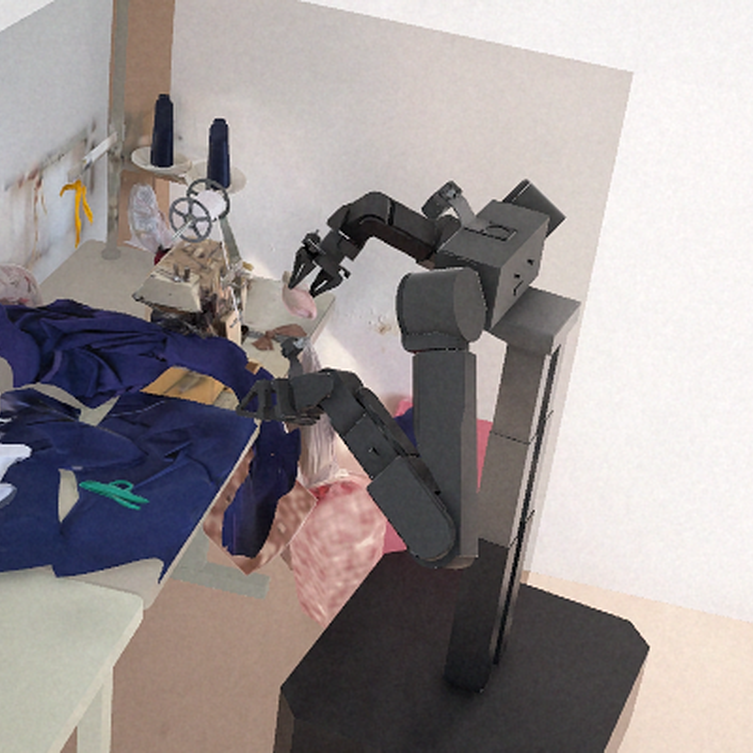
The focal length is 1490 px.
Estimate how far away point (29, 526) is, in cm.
228.8
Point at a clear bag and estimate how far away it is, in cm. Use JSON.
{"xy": [144, 238], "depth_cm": 307.4}
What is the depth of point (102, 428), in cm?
256.8
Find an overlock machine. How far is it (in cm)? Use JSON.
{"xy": [187, 288], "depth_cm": 268.8}
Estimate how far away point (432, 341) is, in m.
2.33
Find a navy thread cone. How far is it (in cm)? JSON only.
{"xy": [221, 134], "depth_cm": 294.4}
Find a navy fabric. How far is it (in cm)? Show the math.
Pixel: (38, 413)
Endpoints: (0, 409), (127, 463)
Size in pixels = √((127 − 0)² + (463 − 409)²) = 138 px
Real size ≈ 24.4 cm
Depth = focal length × real size / size in pixels = 1490 × 24.4 / 138 = 263.4 cm
